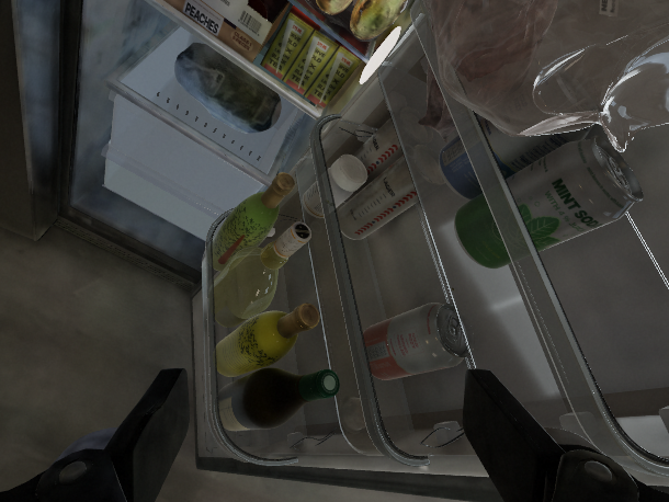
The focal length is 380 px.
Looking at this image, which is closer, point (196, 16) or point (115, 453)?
point (115, 453)

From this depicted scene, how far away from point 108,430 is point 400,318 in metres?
0.348

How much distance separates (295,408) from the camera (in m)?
0.440

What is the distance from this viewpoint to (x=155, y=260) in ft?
3.828

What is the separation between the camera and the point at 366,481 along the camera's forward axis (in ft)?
1.537

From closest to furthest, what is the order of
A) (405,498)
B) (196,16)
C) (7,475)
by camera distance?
(196,16)
(7,475)
(405,498)

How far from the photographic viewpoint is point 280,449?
0.592 meters

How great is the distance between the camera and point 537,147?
315mm

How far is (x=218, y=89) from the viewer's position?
81.0 cm

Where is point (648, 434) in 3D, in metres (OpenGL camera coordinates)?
(0.200, -0.117, -0.260)

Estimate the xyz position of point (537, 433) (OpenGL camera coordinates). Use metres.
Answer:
(0.046, -0.041, -0.091)

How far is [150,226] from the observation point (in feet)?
3.701

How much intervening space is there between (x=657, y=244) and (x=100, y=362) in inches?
48.04

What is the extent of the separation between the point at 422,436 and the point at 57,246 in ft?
3.835

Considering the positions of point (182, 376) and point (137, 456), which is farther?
point (182, 376)

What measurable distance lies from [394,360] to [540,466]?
0.334 metres

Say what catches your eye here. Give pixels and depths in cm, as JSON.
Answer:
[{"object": "crisper drawer", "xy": [188, 167], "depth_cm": 92.9}, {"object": "yellow bottle", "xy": [241, 350], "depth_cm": 50.3}, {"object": "glass bottle", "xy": [248, 294], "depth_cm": 53.2}]

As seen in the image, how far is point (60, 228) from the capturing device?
1.110m
